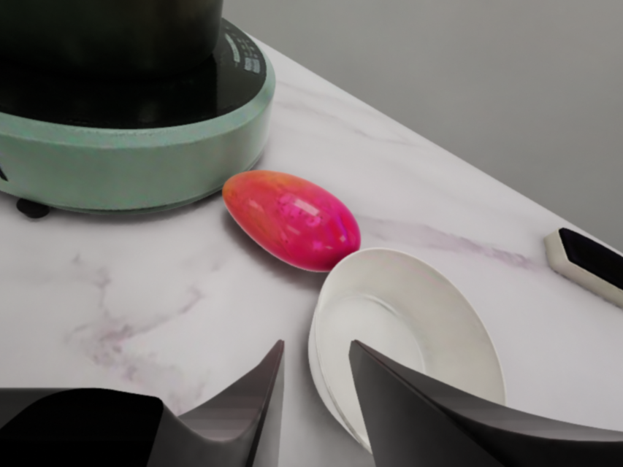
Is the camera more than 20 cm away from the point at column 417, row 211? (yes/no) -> Yes
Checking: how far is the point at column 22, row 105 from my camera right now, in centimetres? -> 12.9 cm, roughly.
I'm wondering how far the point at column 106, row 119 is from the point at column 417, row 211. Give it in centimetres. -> Somewhere around 29.2 cm.
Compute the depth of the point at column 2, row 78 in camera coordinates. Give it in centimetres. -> About 13.5 cm from the camera.
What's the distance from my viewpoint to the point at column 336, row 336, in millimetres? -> I'd estimate 187 mm.
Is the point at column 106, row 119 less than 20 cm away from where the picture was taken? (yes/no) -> Yes
